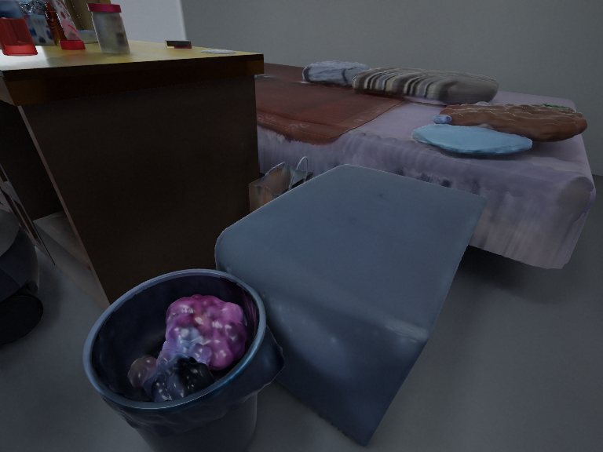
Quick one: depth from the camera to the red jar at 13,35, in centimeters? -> about 61.4 cm
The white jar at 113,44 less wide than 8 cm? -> yes
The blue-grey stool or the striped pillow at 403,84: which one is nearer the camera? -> the blue-grey stool
